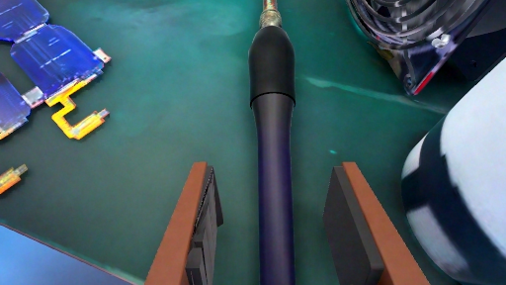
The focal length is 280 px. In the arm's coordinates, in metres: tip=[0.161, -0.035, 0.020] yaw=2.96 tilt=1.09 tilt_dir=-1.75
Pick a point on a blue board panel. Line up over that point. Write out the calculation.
Blue board panel: at (53, 64)
Where the gripper would land: (271, 200)
Error right in the image ≈ -0.116 m
Error up in the image ≈ 0.079 m
Image right, in the arm's axes = (cos(yaw), sin(yaw)) = (cos(2.96), sin(2.96)) = (-0.984, 0.181)
Image up, in the arm's axes = (-sin(yaw), cos(yaw)) = (-0.181, -0.984)
Move = error right × image right + error up × image up = -0.116 × (-0.984, 0.181) + 0.079 × (-0.181, -0.984) = (0.100, -0.099) m
Target = tip + move = (0.161, -0.035) + (0.100, -0.099) = (0.261, -0.134) m
Length of the move = √(0.100² + (-0.099)²) = 0.141 m
Already lined up (within 0.02 m)? 0.141 ≥ 0.02, so no
